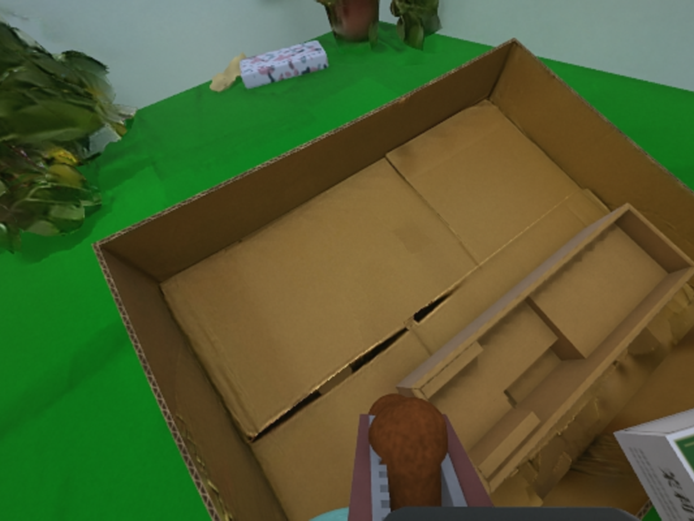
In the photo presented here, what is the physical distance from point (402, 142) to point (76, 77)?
698 mm

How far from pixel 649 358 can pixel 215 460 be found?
377 millimetres

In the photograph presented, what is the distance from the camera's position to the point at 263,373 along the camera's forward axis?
0.862 ft

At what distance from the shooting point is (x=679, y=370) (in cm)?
25.3

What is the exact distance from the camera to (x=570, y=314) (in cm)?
25.0

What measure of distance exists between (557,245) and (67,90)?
0.79 m

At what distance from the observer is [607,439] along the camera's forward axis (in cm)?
24.2

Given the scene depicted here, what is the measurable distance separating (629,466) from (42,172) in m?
0.92

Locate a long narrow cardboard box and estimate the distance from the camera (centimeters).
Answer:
[516, 397], 25.4 centimeters

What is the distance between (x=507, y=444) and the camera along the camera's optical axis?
0.651ft

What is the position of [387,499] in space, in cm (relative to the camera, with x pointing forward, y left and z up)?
(6.9, -0.9, -5.4)

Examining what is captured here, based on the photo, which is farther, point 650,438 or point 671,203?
point 671,203

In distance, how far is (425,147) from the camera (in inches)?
13.97

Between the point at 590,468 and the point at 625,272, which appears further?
the point at 625,272

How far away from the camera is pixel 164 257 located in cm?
27.0

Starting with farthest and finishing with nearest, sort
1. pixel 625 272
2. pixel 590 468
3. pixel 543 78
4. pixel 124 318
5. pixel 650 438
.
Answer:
pixel 543 78 > pixel 625 272 > pixel 590 468 > pixel 124 318 > pixel 650 438

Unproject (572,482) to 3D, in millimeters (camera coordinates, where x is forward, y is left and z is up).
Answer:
(230, -175, -172)

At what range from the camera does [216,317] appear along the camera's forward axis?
11.05 inches
